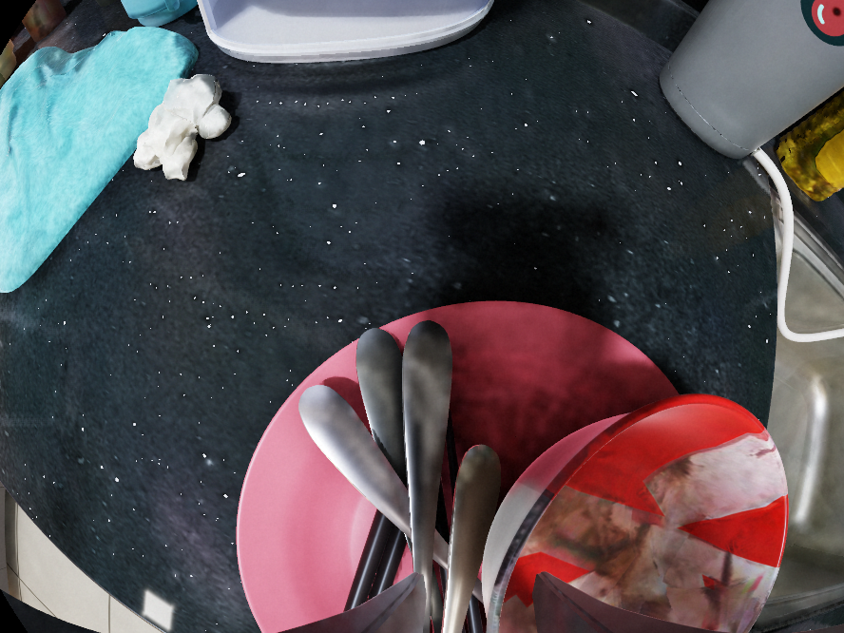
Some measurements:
Query: Would the gripper have to move left or right to meet the bottle at pixel (x=843, y=143)?
Result: right
Query: fingertips—the grey water filter canister at pixel (x=736, y=92) distance?
Result: 12.5 inches
Query: Work out how the tool tip must move in its own frame to touch the metal utensil at pixel (x=422, y=377).
Result: 0.7 inches left, 1.5 inches up and 2.1 inches forward
Query: Along the tool's pointing axis, how far past the tip is the bottle at pixel (x=843, y=143)?
Result: 7.1 inches
Query: Does the point at (x=218, y=478) lie closer than 10 inches to the tips of the claw? Answer yes or no.
Result: yes
Query: What horizontal-and-vertical displacement aligns the gripper with the point at (x=207, y=338)?
Result: 4.9 inches left and 1.7 inches up
Query: does the gripper need to shift left to line up with the point at (x=257, y=522)
Answer yes or no.
Result: yes
